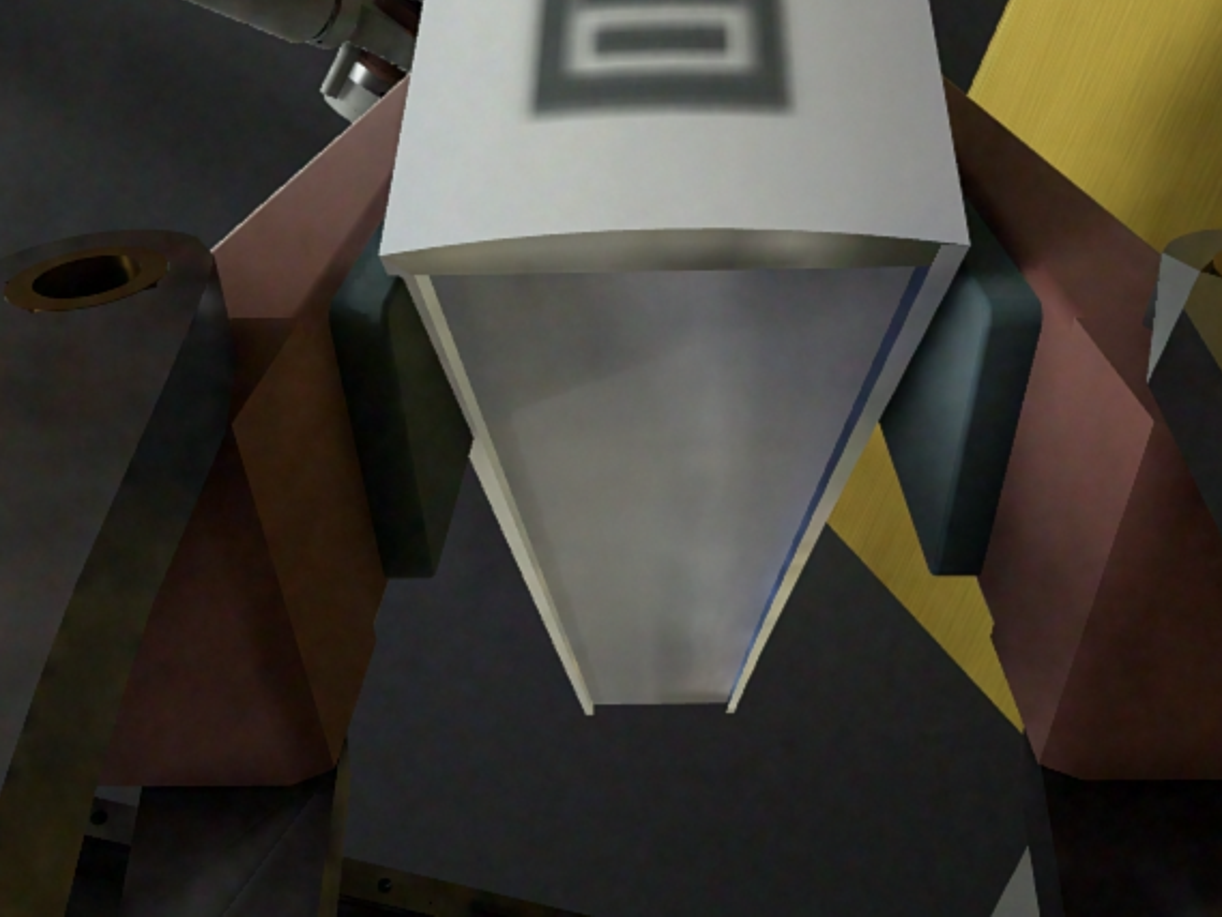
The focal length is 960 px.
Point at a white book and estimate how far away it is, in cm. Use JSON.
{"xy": [641, 243], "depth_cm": 5.0}
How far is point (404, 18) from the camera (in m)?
0.718
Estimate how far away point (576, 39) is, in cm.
5.6
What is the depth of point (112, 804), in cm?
40.0
